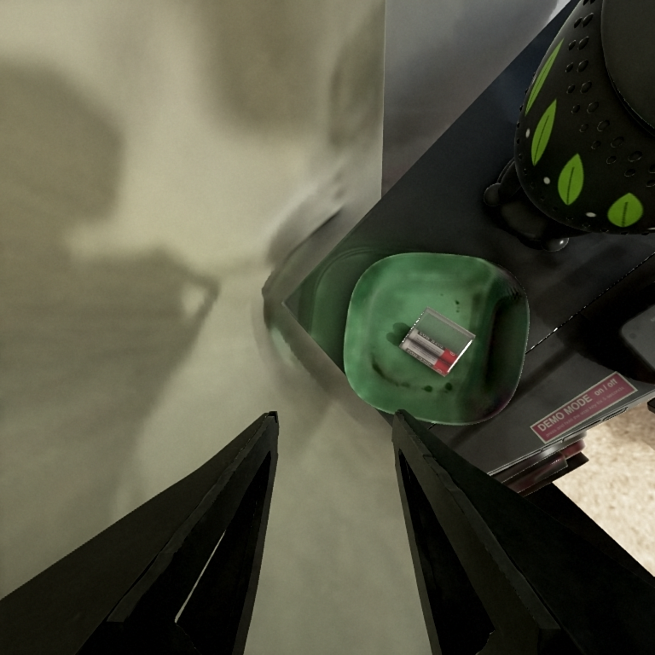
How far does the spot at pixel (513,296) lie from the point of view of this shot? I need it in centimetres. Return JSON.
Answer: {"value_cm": 18.1}
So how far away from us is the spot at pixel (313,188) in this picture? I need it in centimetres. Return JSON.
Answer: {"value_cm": 21.1}
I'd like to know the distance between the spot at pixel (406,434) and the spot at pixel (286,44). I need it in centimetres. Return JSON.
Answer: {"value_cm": 17.2}
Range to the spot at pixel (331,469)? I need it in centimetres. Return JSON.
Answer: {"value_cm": 19.7}
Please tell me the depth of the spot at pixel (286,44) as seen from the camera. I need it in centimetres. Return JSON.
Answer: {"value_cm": 10.9}
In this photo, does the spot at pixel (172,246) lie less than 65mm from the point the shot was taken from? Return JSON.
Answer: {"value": false}
